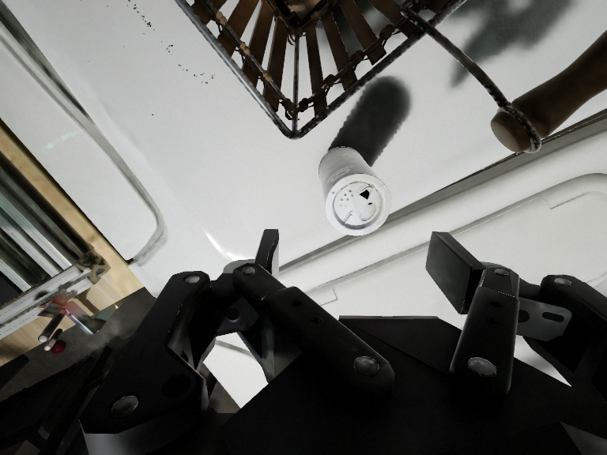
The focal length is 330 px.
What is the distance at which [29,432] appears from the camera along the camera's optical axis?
1215 millimetres

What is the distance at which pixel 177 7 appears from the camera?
0.239 metres

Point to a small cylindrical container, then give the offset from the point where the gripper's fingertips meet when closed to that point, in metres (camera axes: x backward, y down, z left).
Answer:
(354, 216), offset (-0.036, -0.013, -0.007)

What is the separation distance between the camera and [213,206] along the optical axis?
0.298 metres

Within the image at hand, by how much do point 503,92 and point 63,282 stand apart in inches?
21.72

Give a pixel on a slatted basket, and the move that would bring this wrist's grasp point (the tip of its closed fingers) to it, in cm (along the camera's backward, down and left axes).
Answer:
(541, 110), offset (4.3, -5.1, -6.7)

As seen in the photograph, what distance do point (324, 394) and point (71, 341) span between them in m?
1.863

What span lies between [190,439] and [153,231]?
0.299m

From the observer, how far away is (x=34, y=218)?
1.386 ft

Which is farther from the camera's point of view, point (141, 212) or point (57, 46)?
point (141, 212)

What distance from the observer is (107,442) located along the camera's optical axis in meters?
0.062

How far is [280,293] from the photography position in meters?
0.095

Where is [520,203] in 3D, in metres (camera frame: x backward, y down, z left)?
(-0.290, -0.021, -0.190)

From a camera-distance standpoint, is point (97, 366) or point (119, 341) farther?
point (119, 341)

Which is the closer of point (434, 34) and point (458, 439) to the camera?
point (458, 439)

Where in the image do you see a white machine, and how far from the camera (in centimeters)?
(30, 89), 28.5 centimeters

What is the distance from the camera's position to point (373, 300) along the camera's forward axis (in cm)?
32.1

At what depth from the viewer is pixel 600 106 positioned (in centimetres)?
26.3

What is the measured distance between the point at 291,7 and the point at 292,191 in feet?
0.448

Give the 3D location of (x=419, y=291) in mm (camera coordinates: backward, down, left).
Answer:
(-317, 61, -111)
